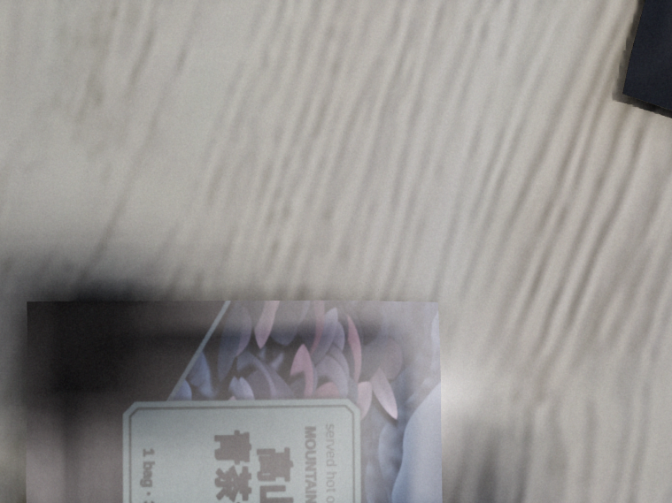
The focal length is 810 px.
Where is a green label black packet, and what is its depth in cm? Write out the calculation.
Position in the image: (273, 461)
Opposite edges: (26, 489), (441, 489)
Span in the image = 441 - 26 = 415 px
Actual span: about 8.9 cm
Distance = focal length * actual span / span in the image = 810 * 8.9 / 415 = 17.4 cm
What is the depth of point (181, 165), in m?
0.180
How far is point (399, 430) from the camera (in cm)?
17.9
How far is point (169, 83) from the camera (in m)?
0.180
